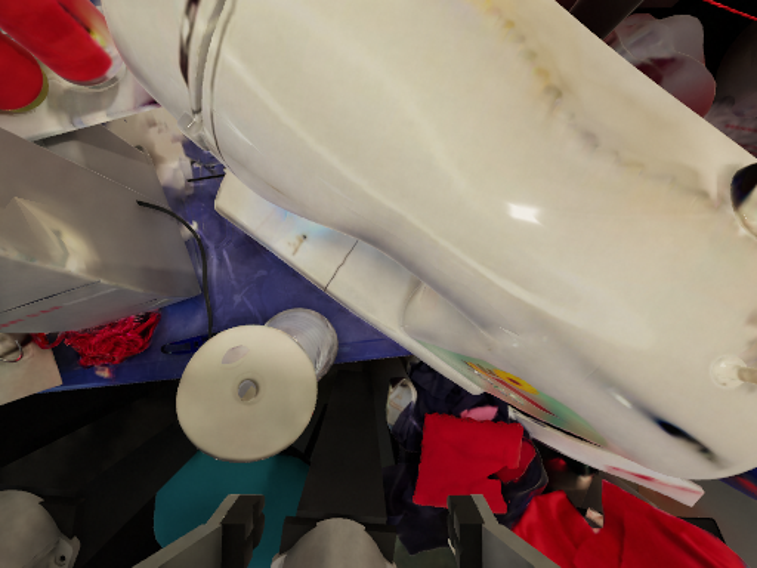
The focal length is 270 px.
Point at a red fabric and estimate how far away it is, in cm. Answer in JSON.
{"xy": [459, 472], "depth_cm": 62.2}
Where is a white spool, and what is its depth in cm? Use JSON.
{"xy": [271, 382], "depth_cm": 23.5}
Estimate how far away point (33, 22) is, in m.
0.19
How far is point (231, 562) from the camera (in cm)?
9.6
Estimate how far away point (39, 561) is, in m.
0.35
